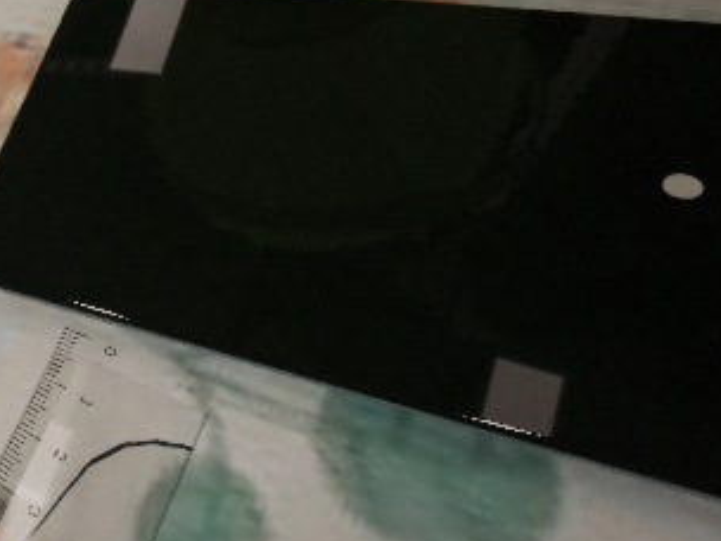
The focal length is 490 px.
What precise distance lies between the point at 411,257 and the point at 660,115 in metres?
0.044

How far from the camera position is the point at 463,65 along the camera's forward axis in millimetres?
97

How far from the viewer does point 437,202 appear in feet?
0.286

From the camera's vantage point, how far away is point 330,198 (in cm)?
8.6

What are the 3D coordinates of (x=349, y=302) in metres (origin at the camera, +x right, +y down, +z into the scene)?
(-0.003, 0.005, 0.080)

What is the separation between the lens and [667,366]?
81mm

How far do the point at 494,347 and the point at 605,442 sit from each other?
18mm

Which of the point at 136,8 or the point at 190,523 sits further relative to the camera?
the point at 136,8

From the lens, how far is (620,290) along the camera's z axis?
0.084 metres

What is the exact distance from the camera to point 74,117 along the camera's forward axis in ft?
0.289

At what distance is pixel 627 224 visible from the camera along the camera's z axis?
0.289 feet

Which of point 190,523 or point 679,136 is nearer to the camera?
point 190,523

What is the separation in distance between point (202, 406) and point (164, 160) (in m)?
0.046

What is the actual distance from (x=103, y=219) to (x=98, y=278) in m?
0.012

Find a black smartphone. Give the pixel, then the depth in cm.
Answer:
[558,304], 8.2 cm

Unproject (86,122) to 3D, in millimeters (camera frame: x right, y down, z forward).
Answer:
(-55, -30, 88)

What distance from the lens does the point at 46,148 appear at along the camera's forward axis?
0.085m
